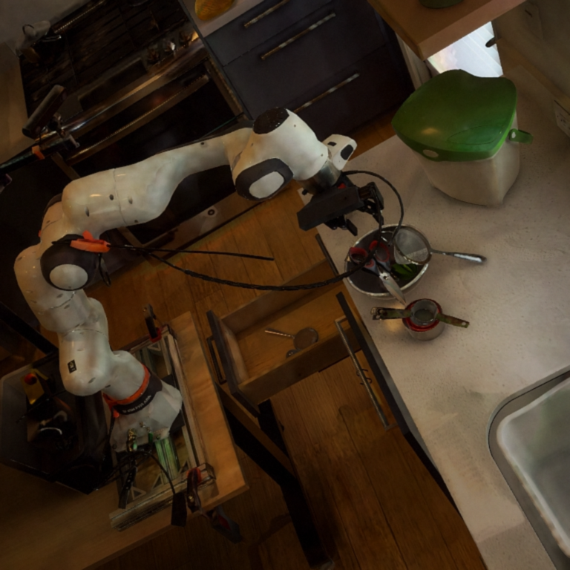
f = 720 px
(1) Checking: how far is the spot at (539, 235) from the conical strainer at pixel (408, 241)? [meters] Round it. Just the number.
Solution: 0.3
(2) Depth reading at the spot at (539, 235)? [meters] Round it. Just the number.
Solution: 1.6
(3) Looking at this photo, what's the depth of the white bin at pixel (470, 148)? [meters] Round it. Just the number.
Solution: 1.5
(4) For the conical strainer at pixel (408, 241) and the drawer at pixel (295, 51), whose distance to the camera is larger?
Solution: drawer
(5) Find the real distance, not the image one, between the white bin at pixel (470, 148) and the drawer at pixel (295, 51). [meters] Round it. Just the number.
Solution: 1.6
(6) The spot at (281, 246) closer than 2 m to the lens? Write 1 for yes and 0 for no.
Solution: 0
